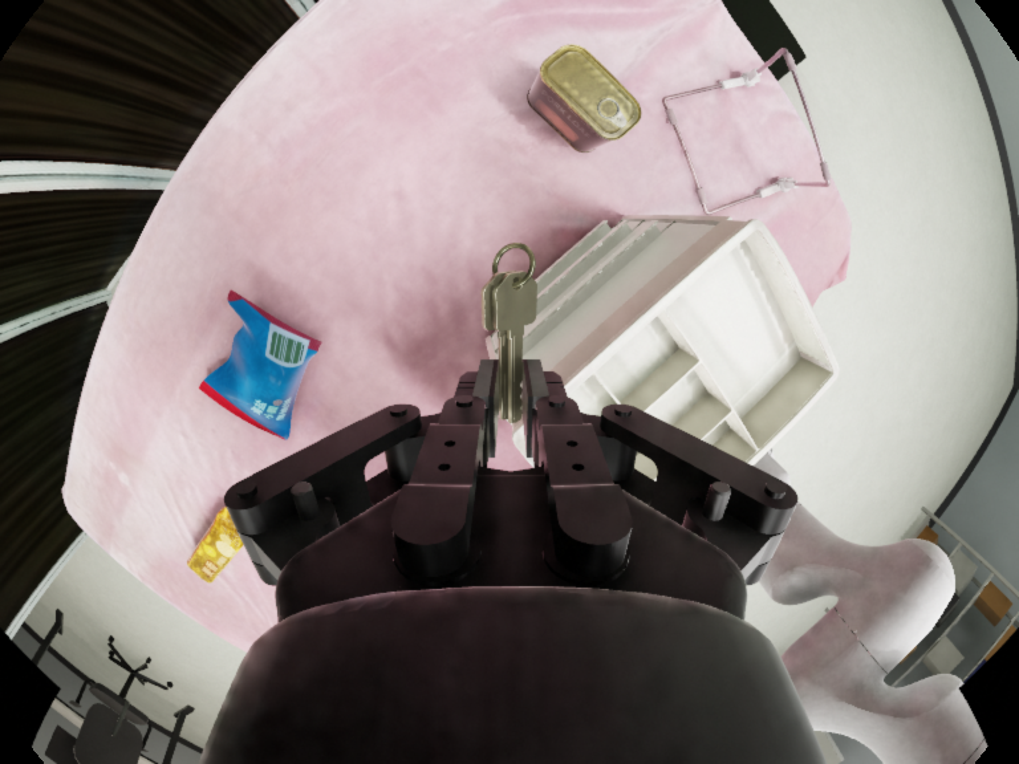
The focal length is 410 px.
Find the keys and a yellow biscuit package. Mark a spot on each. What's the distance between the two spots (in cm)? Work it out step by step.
Keys: pixel (511, 287), depth ≈ 14.1 cm
Yellow biscuit package: pixel (220, 549), depth ≈ 46.4 cm
Gap in the image plane ≈ 50.0 cm
Depth gap = 46.4 - 14.1 = 32.3 cm
Straight-line distance = √(gap in the image plane² + depth gap²) = √(50.0² + 32.3²) = 59.5 cm
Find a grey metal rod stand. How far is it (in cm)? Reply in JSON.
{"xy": [748, 77], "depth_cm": 34.6}
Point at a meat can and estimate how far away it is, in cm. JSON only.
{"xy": [581, 86], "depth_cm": 29.2}
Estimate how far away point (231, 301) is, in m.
0.362
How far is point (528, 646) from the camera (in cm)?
2.4
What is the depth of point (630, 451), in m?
0.111
